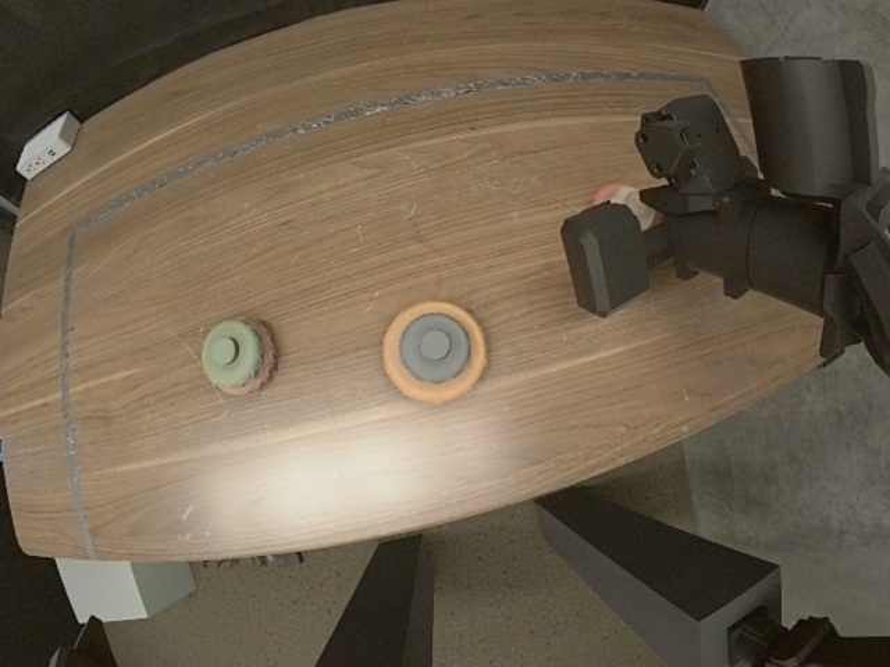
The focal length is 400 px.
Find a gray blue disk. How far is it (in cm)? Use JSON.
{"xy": [431, 339], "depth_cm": 32.5}
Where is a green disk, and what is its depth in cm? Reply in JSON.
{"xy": [238, 360], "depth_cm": 32.8}
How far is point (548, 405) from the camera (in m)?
0.359
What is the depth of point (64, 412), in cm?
34.2
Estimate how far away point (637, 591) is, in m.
0.471
